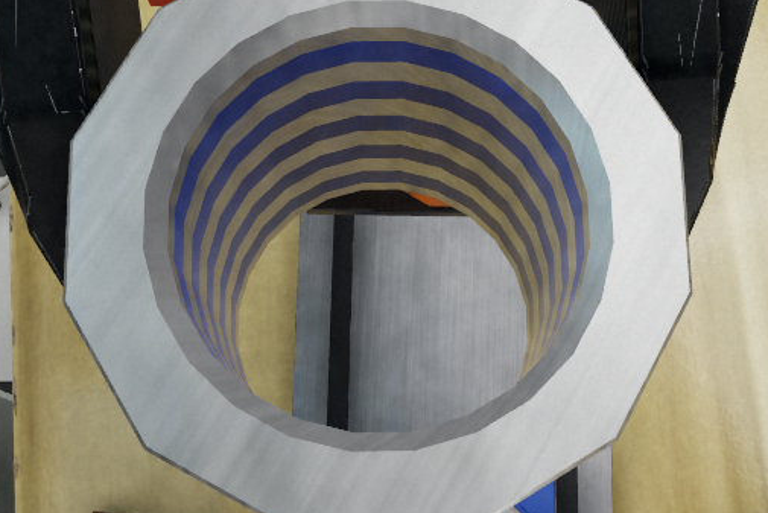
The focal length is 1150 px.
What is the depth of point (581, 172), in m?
0.088
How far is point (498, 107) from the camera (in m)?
0.097
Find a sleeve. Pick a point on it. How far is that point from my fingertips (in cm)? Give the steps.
Where the fingertips would meet: pixel (399, 226), depth: about 9.1 cm
Sleeve: pixel (268, 130), depth: about 10.2 cm
Forward = object depth - fingertip depth = 10.2 - 9.1 = 1.1 cm
Right of the fingertips: about -1.2 cm
Down from the fingertips: about -0.9 cm
Total distance = sqrt(forward^2 + right^2 + down^2) = sqrt(1.1^2 + (-1.2)^2 + (-0.9)^2) = 1.9 cm
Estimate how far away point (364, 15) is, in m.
0.090
